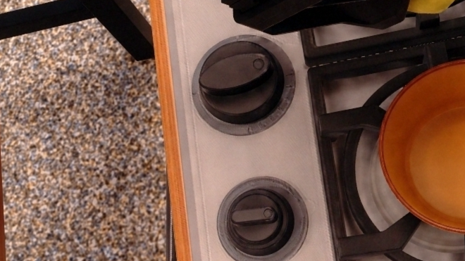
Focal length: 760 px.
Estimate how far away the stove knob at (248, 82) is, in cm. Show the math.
Actual size: about 4.7 cm
Opposite edges: (198, 82), (284, 82)
Apparent size = 284 - 198 = 86 px
Depth = focal length * actual size / apparent size = 760 * 4.7 / 86 = 41.5 cm
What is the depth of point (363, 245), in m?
0.370
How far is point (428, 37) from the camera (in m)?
0.401
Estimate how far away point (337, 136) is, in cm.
39.7
